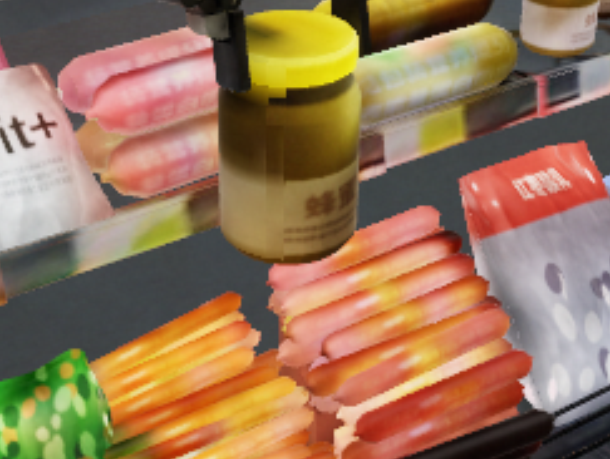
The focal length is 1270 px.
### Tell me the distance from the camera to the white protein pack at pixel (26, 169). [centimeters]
Roughly 91.3 cm

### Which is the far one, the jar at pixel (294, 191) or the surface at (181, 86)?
The surface at (181, 86)

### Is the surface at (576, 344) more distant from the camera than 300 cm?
No

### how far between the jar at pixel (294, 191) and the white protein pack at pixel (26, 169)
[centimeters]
Roughly 37.6 cm

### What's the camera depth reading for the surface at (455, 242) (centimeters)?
Roughly 119.4 cm

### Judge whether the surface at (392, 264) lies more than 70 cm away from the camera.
Yes

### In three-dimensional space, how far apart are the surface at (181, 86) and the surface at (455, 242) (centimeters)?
Roughly 35.3 cm

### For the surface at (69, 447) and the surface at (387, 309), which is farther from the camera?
The surface at (387, 309)

